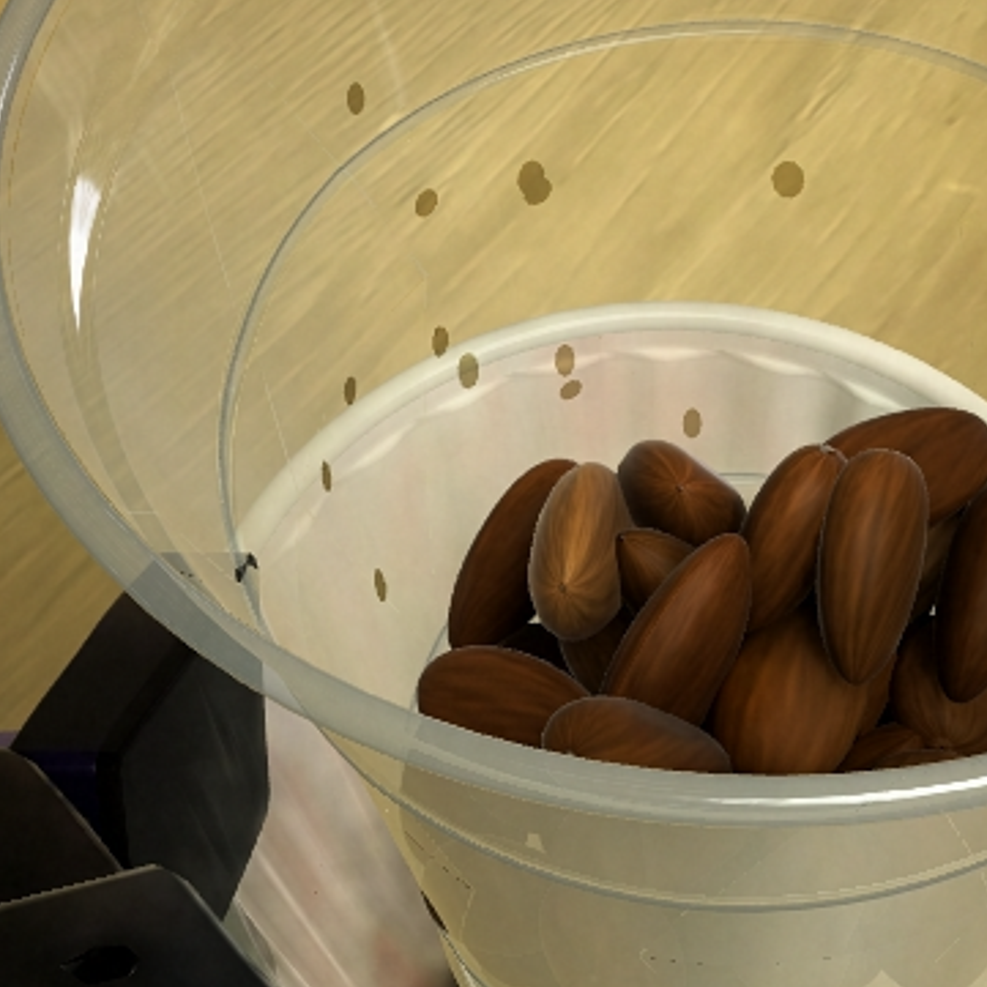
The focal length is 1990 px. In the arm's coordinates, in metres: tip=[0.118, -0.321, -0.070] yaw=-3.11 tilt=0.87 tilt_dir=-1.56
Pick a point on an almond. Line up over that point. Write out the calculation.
Almond: at (835, 518)
Going straight down, the gripper lands at: (733, 781)
Gap right in the image ≈ 0.009 m
Gap up in the image ≈ 0.018 m
Image right, in the arm's axes = (cos(yaw), sin(yaw)) = (cos(-3.11), sin(-3.11)) = (-1.000, -0.032)
Image up, in the arm's axes = (-sin(yaw), cos(yaw)) = (0.032, -1.000)
Move = gap right × image right + gap up × image up = 0.009 × (-1.000, -0.032) + 0.018 × (0.032, -1.000) = (-0.008, -0.018) m
New position = tip + move = (0.118, -0.321) + (-0.008, -0.018) = (0.110, -0.339) m
Length of the move = √((-0.008)² + (-0.018)²) = 0.01970 m
Lined up to begin with (within 0.02 m)? 0.01970 < 0.02, so yes
